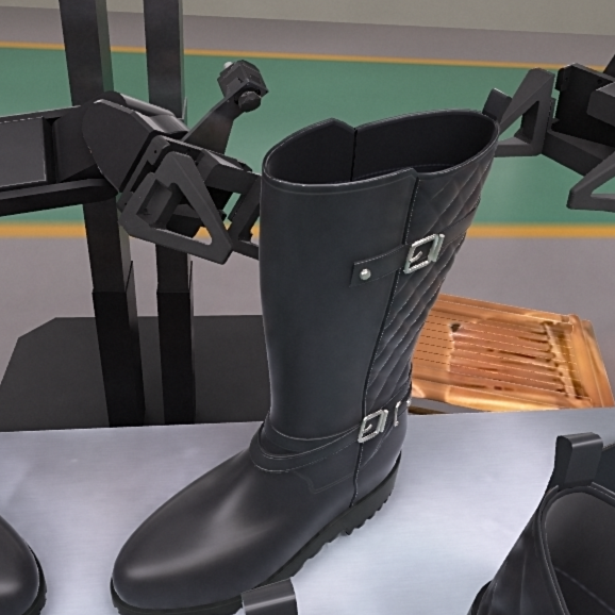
Question: Could you estimate how far pixel (221, 467) is from the camera? Round it.
Answer: Depth: 48 centimeters.

Question: Ranking pixel (392, 510) and the black boot at pixel (381, 209) by distance from the camera, which comes out farther?
Answer: Pixel (392, 510).

Question: Calculate the distance from the black boot at pixel (381, 209) to pixel (181, 453). Round it.
Answer: ~34 centimeters

